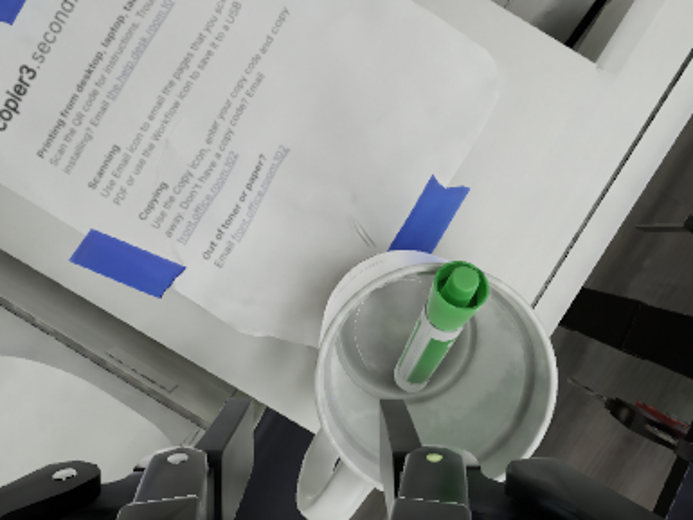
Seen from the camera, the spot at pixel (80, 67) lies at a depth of 27.4 cm.
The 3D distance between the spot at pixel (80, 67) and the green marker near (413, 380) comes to 26.0 cm.
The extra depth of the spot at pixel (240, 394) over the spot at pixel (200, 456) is 23.4 cm.
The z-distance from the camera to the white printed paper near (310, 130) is 27.7 cm.
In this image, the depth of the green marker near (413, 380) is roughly 23.6 cm.
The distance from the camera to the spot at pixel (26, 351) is 24.1 cm.
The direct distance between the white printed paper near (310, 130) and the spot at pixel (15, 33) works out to 18.3 cm.
